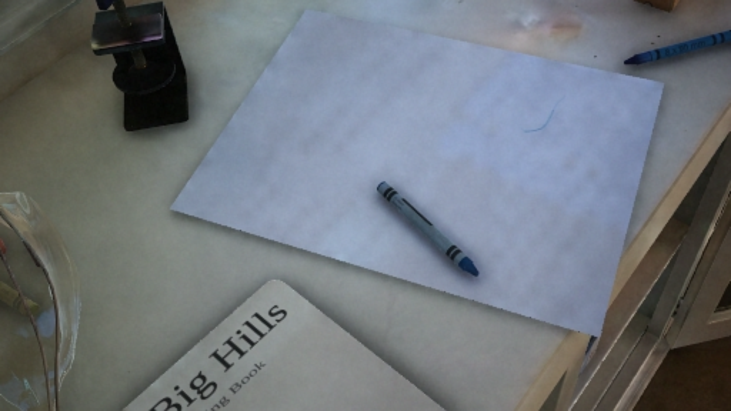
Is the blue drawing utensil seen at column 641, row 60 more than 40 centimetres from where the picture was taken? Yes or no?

Yes.

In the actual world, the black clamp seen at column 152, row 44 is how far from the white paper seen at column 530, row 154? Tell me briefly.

Around 26.0 centimetres, point to point.

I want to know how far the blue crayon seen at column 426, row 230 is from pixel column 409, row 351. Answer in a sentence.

My estimate is 8.0 centimetres.

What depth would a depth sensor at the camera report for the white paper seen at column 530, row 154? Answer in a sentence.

It's roughly 53.4 centimetres from the lens.

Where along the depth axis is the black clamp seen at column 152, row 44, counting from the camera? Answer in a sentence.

The depth is 52.7 centimetres.

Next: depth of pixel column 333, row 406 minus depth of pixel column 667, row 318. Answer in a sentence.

Depth difference is -106.2 centimetres.

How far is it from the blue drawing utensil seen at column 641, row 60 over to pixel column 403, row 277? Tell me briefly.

About 24.9 centimetres.

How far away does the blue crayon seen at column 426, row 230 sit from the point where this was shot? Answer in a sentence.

That's 49.3 centimetres.

